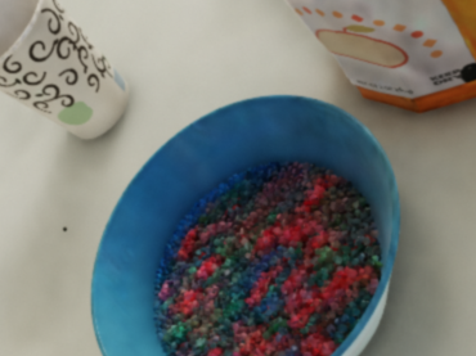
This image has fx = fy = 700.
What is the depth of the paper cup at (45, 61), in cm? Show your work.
Actual size ≈ 7.3 cm
Opposite edges: (6, 93), (83, 32)
Apparent size = √((83 − 6)² + (93 − 32)²) = 98 px
Distance from the camera = focal length × actual size / apparent size = 700 × 7.3 / 98 = 52.1 cm
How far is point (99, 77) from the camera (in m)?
0.53
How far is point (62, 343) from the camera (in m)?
0.49
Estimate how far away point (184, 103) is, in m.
0.52
